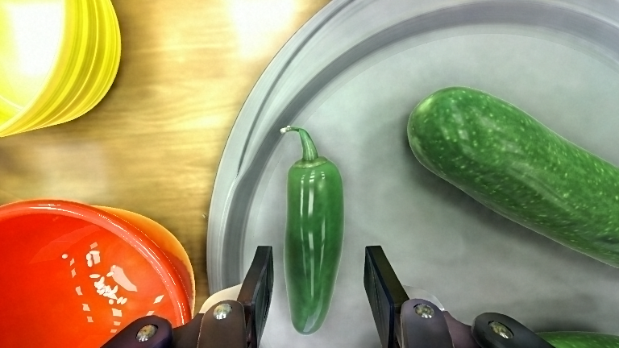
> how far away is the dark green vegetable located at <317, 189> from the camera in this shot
It's 115 mm away.
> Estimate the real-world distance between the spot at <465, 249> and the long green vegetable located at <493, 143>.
I'd say 84 mm.
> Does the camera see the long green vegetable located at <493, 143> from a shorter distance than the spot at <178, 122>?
yes
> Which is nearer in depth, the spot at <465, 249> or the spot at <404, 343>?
The spot at <404, 343> is the nearer one.
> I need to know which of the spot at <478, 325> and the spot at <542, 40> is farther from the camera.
The farther one is the spot at <542, 40>.
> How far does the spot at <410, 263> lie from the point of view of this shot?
Its depth is about 154 mm.
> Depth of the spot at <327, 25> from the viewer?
128 mm, roughly.
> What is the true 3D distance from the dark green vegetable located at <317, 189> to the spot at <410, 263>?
~87 mm
